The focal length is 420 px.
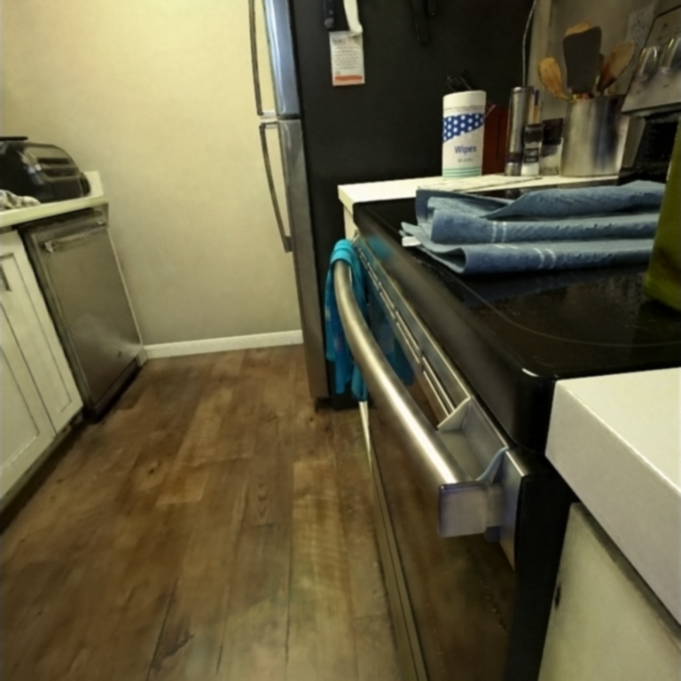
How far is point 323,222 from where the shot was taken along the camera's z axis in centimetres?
147.4

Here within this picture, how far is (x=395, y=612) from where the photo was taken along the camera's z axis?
0.90m

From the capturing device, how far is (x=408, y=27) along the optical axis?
1.26m

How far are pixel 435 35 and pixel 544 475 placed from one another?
58.10 inches

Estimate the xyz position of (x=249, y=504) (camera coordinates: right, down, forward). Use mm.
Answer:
(-293, 529, 1352)

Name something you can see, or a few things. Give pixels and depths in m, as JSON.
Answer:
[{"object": "wooden utensils", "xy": [544, 70], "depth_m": 0.946}, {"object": "steel utensil holder", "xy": [589, 118], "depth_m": 0.896}, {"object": "white utensil", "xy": [356, 22], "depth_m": 1.229}, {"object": "wooden spoon", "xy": [623, 56], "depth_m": 0.786}, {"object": "blue towel", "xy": [591, 242], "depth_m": 0.361}, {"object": "black spatula", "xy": [585, 67], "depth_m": 0.834}]

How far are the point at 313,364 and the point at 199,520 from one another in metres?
0.69

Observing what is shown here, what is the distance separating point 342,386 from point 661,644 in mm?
695

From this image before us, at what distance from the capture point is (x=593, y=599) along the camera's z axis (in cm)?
18.3

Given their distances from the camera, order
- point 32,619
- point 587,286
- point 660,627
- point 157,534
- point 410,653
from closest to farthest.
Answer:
point 660,627 → point 587,286 → point 410,653 → point 32,619 → point 157,534

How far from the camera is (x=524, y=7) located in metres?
1.27

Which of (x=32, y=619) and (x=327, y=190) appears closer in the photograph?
(x=32, y=619)

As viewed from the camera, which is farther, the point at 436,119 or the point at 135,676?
the point at 436,119

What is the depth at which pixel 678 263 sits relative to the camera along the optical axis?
0.22 metres

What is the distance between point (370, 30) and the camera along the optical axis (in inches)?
49.58

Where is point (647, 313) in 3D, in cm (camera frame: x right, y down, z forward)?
(17.0, -1.5, 23.2)

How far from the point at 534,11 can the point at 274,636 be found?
188.5cm

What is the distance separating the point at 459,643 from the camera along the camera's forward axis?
1.223ft
